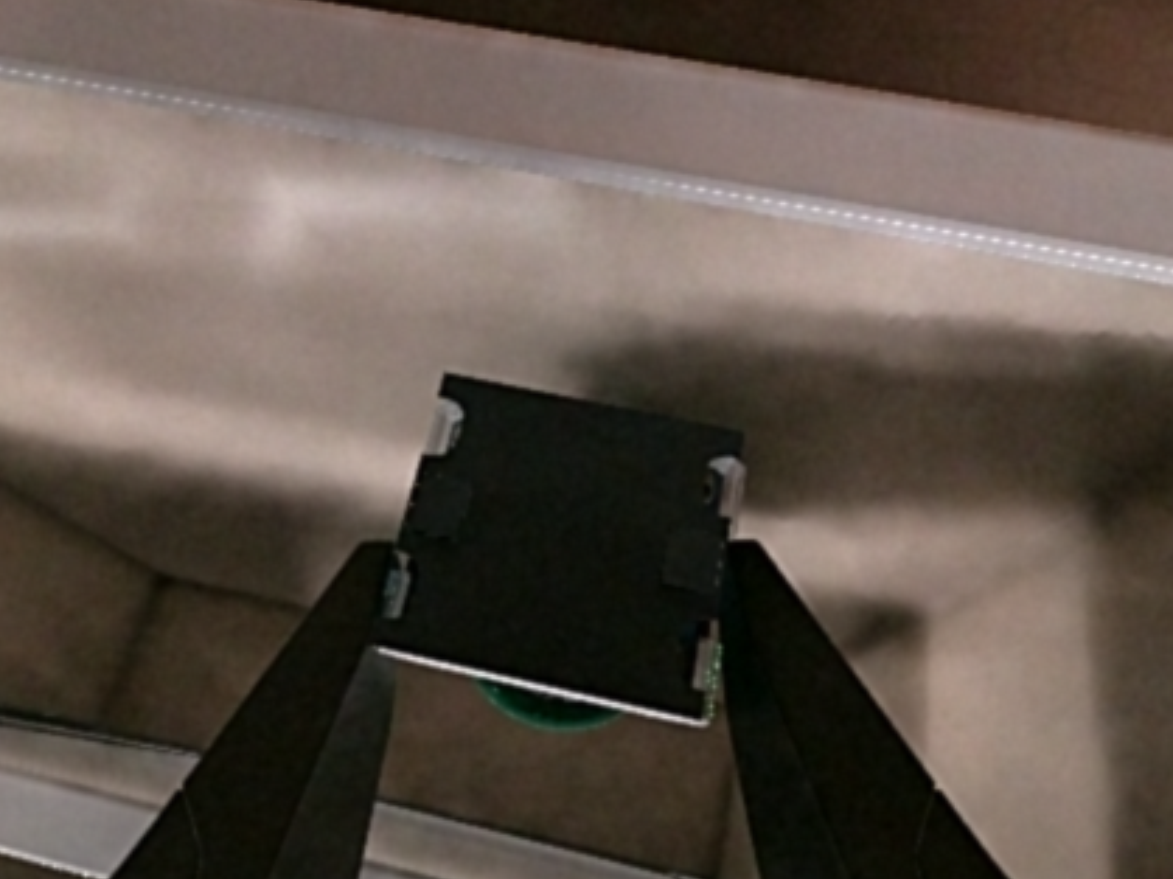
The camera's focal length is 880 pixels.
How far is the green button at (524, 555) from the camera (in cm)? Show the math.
Actual size: about 3.2 cm
Edge pixels: (400, 530), (721, 595)
Size in pixels = sqrt((721 - 400)^2 + (595 - 530)^2) = 328 px
Distance = focal length * actual size / size in pixels = 880 * 3.2 / 328 = 8.6 cm
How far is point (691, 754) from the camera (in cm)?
34.5
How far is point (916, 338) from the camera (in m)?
0.091
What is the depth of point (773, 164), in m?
0.063
